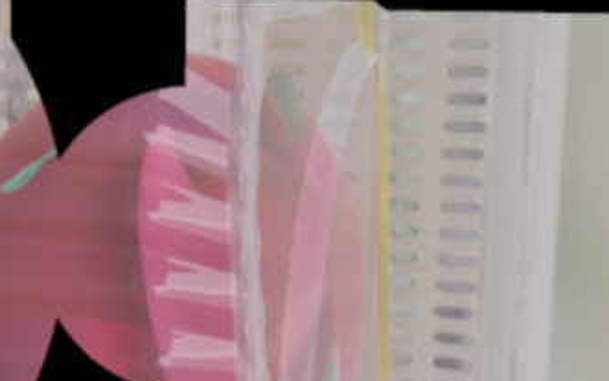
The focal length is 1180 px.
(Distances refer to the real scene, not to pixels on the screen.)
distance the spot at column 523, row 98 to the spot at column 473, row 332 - 61 mm
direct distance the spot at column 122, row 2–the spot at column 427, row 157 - 295 mm
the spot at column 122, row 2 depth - 18 mm
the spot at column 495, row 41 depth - 302 mm
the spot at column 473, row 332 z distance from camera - 312 mm
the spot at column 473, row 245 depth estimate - 309 mm
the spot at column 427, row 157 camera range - 311 mm
